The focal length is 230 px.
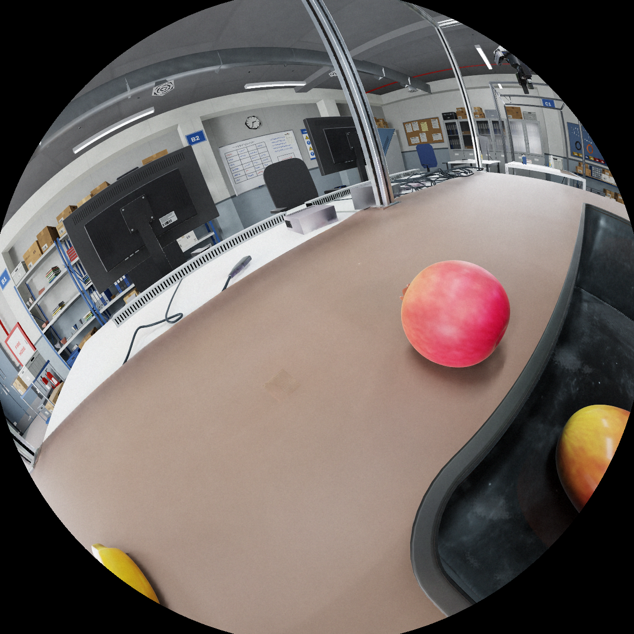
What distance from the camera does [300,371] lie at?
7.61 inches

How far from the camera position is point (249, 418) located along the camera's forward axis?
166mm

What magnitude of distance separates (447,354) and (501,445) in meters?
0.07

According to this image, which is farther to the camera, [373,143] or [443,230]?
[373,143]

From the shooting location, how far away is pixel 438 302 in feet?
0.39

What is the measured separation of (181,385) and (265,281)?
0.22 m

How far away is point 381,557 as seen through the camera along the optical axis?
6.5 centimetres

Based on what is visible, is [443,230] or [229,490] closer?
[229,490]

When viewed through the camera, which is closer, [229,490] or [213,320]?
[229,490]

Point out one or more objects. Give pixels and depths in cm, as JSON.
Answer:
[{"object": "red pomegranate", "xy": [475, 317], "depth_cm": 10.4}]

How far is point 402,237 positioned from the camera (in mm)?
364

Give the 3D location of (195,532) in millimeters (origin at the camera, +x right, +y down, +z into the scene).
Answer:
(-85, 151, 89)

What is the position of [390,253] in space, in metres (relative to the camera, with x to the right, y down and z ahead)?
(0.113, -0.098, 0.326)

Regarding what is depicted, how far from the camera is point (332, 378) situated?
17.7 cm

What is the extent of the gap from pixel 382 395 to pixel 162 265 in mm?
890

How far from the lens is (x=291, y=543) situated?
0.08m

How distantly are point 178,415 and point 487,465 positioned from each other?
261 mm

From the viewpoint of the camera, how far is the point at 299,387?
0.18 metres
